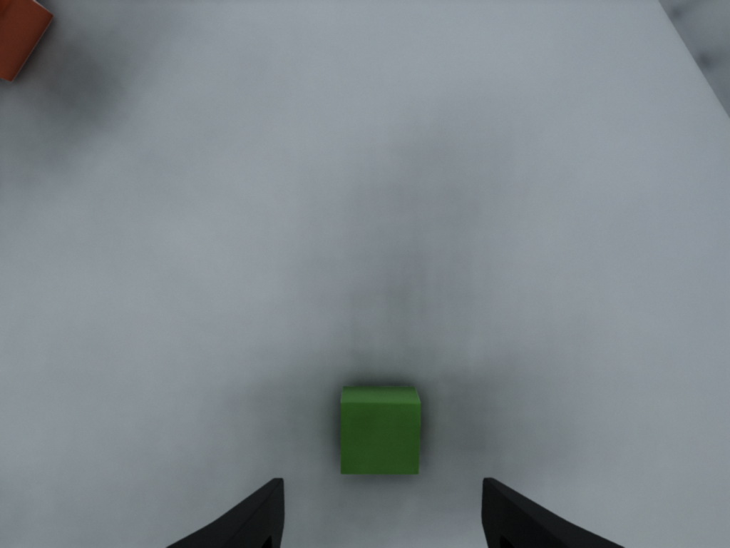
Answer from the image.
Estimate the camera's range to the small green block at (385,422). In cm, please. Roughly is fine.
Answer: About 14 centimetres
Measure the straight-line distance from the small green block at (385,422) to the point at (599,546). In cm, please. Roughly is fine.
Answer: About 8 centimetres
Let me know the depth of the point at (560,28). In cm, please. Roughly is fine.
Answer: About 14 centimetres
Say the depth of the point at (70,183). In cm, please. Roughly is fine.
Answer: About 14 centimetres
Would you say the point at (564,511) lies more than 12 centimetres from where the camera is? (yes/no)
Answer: Yes
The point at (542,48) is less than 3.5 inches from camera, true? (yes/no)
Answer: No
